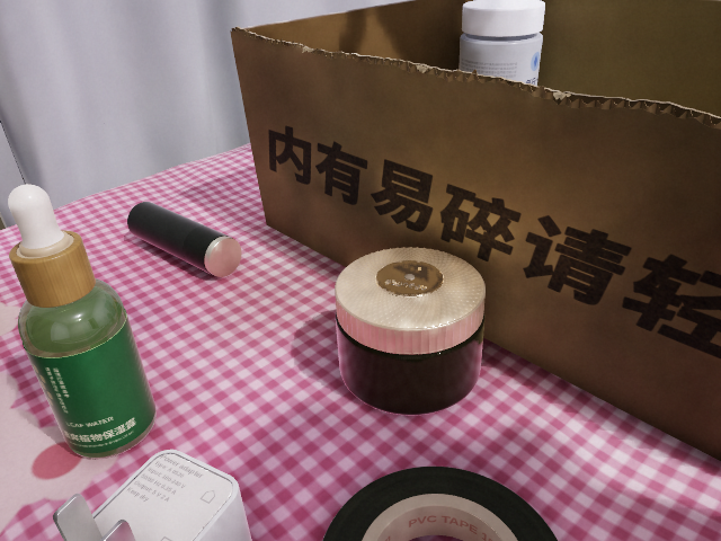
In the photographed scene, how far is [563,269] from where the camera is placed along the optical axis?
19.6 cm

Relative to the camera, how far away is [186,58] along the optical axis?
47.96 inches

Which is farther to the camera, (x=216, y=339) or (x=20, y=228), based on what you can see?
(x=216, y=339)

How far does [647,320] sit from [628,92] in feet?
0.743

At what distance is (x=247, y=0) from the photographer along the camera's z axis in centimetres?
122.8

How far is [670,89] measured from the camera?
338 millimetres

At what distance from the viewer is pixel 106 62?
1.168m

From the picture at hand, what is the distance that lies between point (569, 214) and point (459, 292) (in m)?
0.044

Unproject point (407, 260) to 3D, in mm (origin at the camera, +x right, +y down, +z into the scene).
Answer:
(17, -4, 217)

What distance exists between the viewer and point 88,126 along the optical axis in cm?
112.5

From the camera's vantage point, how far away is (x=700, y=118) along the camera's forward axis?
145 millimetres

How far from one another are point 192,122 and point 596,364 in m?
1.214

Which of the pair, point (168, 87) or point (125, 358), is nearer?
point (125, 358)

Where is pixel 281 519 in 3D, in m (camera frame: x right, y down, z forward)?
(-0.024, 0.074, 0.174)

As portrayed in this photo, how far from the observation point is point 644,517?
0.553ft

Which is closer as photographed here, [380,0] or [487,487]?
[487,487]

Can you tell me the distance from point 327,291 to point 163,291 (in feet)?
0.265
